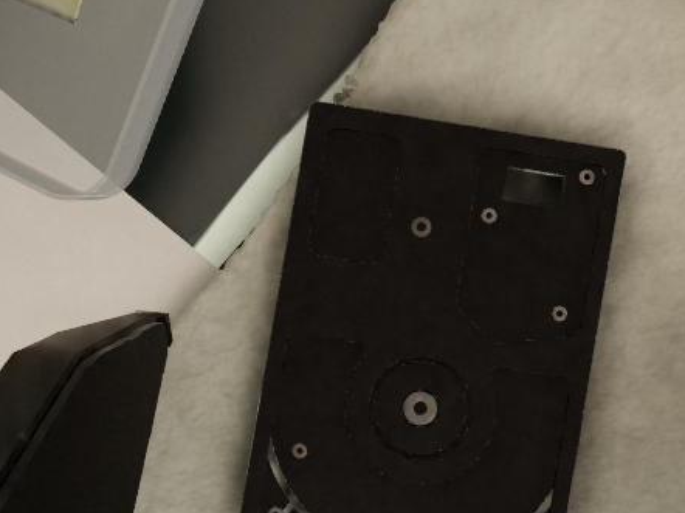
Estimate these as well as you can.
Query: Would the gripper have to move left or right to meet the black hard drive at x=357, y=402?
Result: left
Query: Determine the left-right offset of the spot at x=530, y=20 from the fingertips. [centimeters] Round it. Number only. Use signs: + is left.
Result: -2
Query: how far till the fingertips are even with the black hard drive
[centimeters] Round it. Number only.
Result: 3
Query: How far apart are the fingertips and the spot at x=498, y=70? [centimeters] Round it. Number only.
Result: 8
